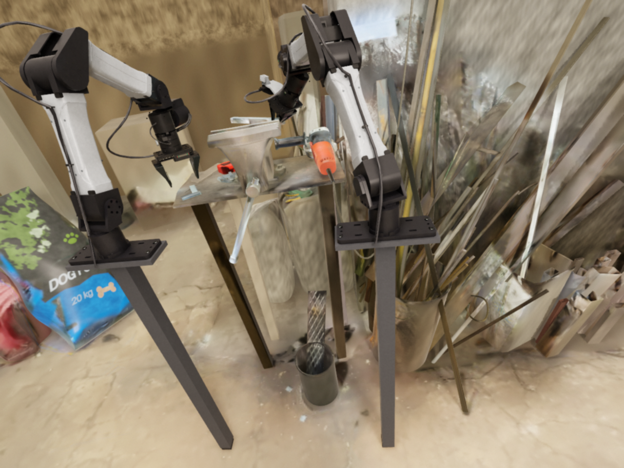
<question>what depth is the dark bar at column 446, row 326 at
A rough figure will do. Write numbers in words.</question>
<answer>one hundred sixteen centimetres</answer>
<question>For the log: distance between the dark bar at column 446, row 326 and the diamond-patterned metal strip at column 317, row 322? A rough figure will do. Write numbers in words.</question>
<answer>fifty centimetres</answer>
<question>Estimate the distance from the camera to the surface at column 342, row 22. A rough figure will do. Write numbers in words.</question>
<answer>sixty-three centimetres</answer>
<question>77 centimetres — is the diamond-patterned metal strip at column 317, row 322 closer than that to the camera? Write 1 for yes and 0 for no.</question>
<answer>0</answer>
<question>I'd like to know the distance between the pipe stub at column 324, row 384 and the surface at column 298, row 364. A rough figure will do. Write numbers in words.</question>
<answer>thirteen centimetres</answer>
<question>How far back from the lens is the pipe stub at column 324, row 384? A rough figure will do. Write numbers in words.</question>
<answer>one hundred twenty-four centimetres</answer>
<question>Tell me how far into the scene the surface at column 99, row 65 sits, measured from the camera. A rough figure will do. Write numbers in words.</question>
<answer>sixty-seven centimetres</answer>
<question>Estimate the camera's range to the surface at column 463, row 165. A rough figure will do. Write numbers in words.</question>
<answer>one hundred sixteen centimetres</answer>
